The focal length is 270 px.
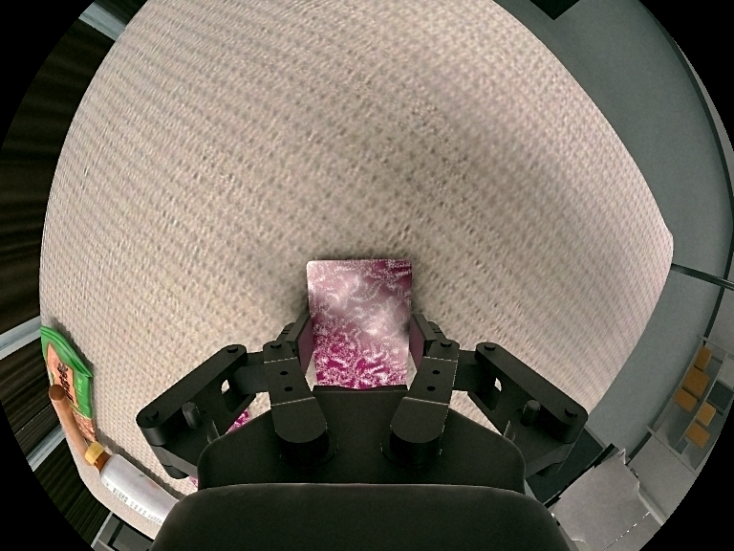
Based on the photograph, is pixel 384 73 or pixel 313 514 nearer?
pixel 313 514

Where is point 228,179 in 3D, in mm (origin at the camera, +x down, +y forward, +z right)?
(-56, 135, -81)

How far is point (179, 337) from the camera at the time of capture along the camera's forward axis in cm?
15.5

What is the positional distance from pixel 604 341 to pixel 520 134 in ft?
0.667

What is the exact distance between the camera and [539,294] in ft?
0.525

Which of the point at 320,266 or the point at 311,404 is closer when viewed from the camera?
the point at 311,404

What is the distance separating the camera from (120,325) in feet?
0.496

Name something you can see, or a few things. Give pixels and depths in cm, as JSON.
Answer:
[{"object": "white bottle", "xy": [148, 484], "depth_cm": 18.1}, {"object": "playing card", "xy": [349, 319], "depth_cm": 14.5}]

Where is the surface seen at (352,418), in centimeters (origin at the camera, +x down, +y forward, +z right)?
(3.9, 6.6, -0.4)

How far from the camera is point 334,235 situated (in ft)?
0.482

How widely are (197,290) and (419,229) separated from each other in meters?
0.144

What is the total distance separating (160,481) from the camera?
0.203m

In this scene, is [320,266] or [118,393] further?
[118,393]

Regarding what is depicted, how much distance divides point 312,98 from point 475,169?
0.103 m

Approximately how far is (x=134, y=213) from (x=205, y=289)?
0.264 feet

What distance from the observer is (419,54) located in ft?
0.397

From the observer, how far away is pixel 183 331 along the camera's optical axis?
155 mm

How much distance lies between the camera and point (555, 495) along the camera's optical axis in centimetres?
25.3
